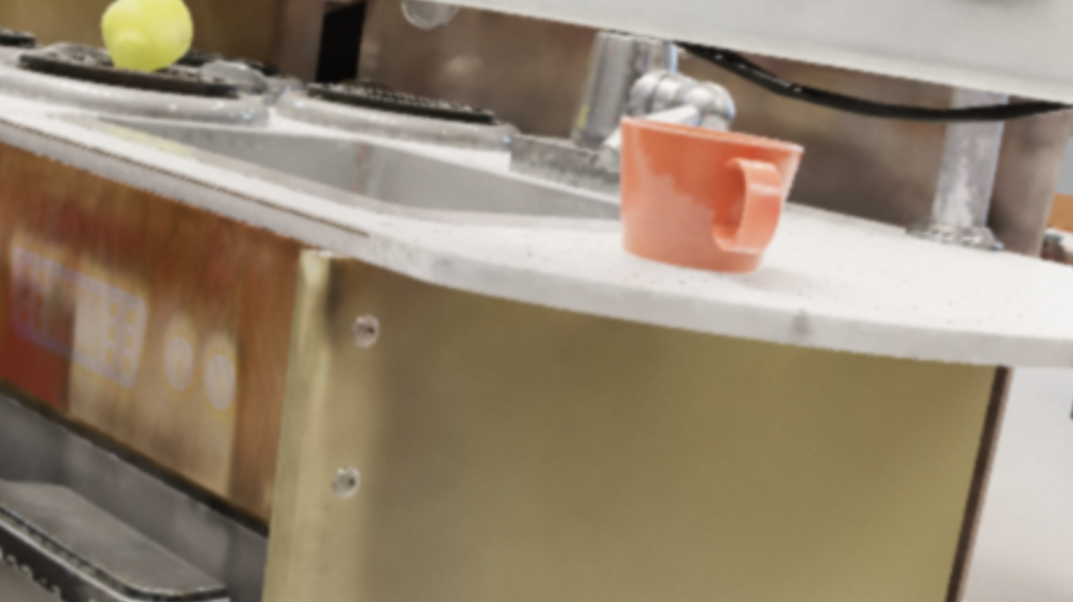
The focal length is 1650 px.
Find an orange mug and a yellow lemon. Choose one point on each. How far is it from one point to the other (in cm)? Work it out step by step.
Orange mug: at (723, 208), depth ~ 50.0 cm
Yellow lemon: at (163, 31), depth ~ 77.0 cm
Gap in the image plane ~ 26.8 cm
Depth gap = 77.0 - 50.0 = 27.0 cm
Total distance = sqrt(gap in the image plane**2 + depth gap**2) = sqrt(26.8**2 + 27.0**2) = 38.0 cm
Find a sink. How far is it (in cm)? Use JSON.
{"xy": [342, 177], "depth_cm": 78.3}
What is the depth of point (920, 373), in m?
0.728
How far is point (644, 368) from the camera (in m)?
0.597
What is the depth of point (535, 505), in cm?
57.7
